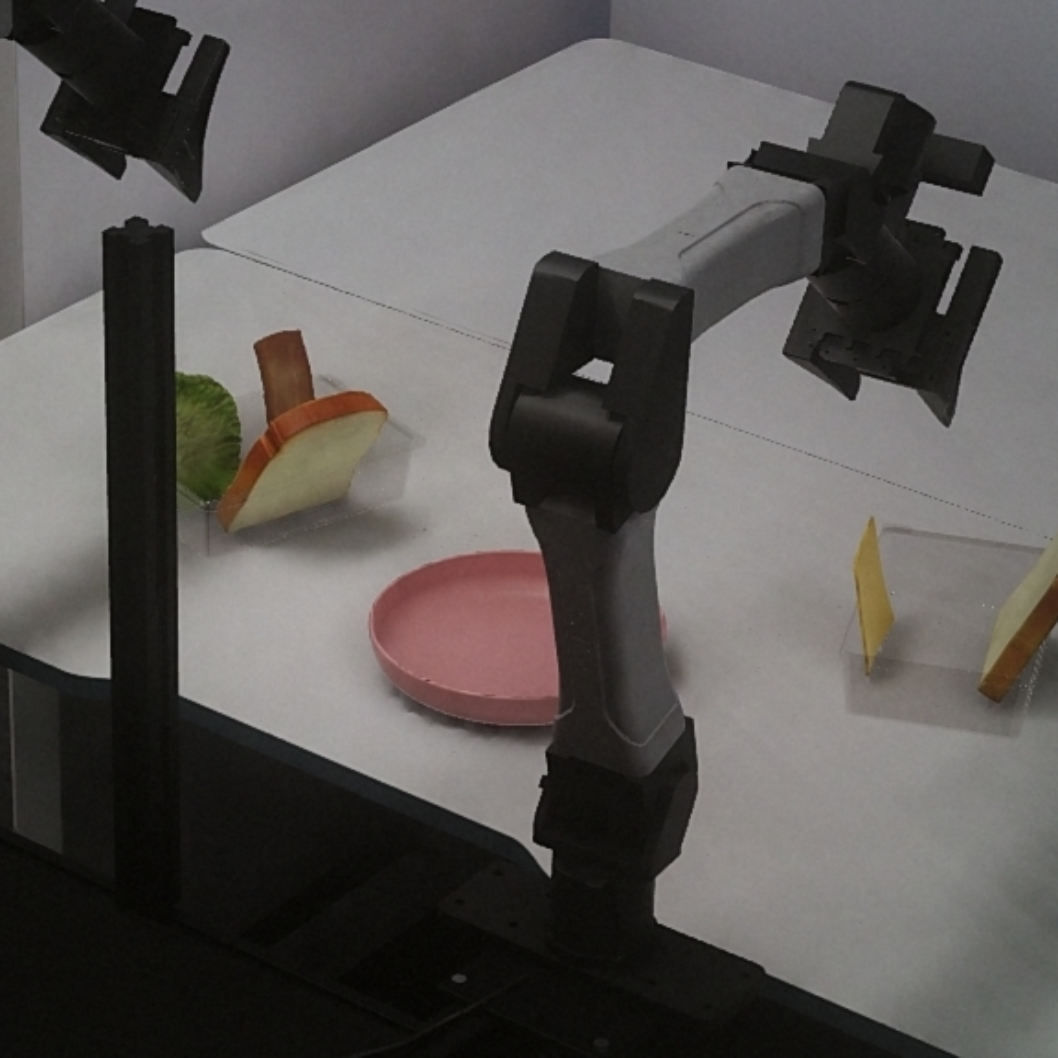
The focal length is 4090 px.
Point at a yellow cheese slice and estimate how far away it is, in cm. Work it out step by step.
Position in the image: (866, 570)
Endpoints: (865, 529), (880, 644)
Apparent size = sqrt((880 - 865)^2 + (644 - 529)^2) = 116 px
True size ≈ 8.4 cm
Depth = focal length * true size / apparent size = 4090 * 8.4 / 116 = 296.2 cm
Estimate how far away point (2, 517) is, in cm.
302.7
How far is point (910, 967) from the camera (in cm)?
253.5
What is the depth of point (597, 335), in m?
2.281
